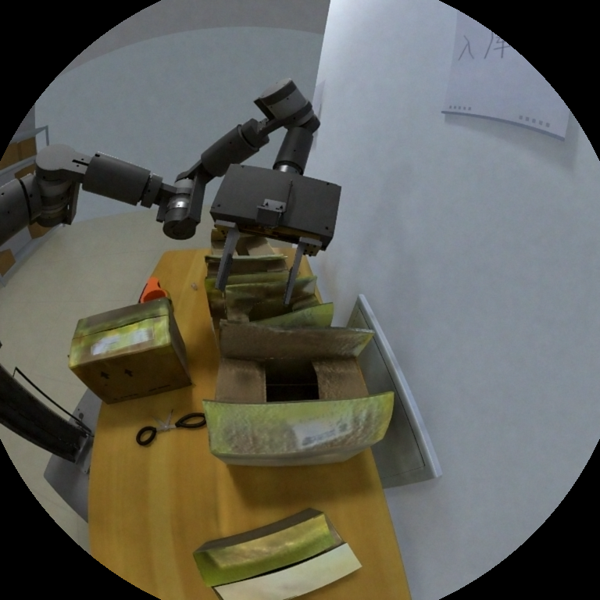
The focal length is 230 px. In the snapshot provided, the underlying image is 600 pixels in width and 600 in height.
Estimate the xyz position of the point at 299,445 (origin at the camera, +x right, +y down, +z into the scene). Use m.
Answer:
(0.000, 0.174, 0.234)

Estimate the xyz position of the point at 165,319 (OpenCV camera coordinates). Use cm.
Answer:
(-24.7, 3.5, 36.6)

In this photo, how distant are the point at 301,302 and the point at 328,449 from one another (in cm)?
29.4

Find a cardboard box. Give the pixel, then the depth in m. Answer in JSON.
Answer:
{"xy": [150, 348], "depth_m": 0.324}

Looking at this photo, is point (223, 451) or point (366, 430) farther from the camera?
point (366, 430)

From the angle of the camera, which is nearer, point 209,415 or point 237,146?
point 209,415

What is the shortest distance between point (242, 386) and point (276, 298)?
0.679ft

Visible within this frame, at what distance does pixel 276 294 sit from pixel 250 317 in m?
0.08

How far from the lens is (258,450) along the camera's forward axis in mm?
224

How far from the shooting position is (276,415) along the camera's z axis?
221mm

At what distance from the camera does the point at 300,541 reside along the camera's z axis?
180 millimetres

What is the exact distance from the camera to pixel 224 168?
0.35 metres

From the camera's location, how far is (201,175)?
1.233 feet

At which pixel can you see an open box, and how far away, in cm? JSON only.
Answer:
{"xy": [297, 429], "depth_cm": 23.3}

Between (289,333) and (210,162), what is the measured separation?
13.03 inches

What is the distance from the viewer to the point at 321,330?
311 millimetres

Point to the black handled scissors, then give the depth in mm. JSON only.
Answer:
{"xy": [176, 425], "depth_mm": 357}

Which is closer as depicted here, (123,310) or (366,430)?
(366,430)

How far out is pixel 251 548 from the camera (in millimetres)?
162

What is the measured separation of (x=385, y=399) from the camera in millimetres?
243
